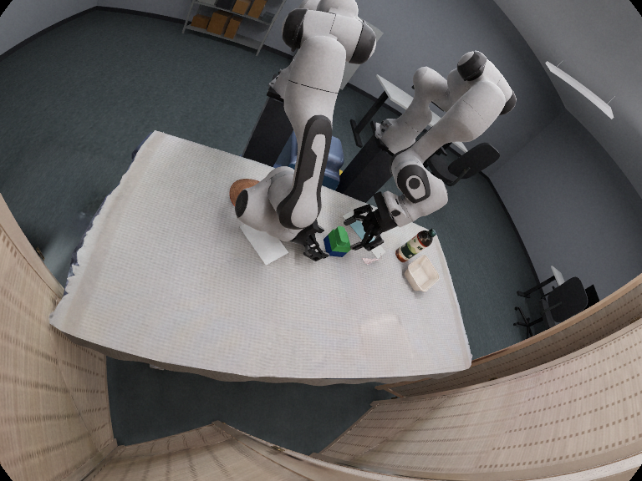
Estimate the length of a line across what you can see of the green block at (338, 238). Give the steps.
Actual size: about 8.2 cm
Opposite edges: (336, 228), (342, 252)
Apparent size = sqrt((342 - 336)^2 + (252 - 228)^2) = 25 px
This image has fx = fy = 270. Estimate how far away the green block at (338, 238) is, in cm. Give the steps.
Depth = focal length * actual size / apparent size = 270 * 8.2 / 25 = 88.6 cm
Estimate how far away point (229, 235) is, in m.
0.734
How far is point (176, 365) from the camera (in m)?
0.491
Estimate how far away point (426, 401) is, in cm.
105.2
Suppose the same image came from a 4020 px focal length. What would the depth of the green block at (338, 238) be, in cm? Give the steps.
Depth = focal length * actual size / apparent size = 4020 * 8.2 / 25 = 1318.6 cm
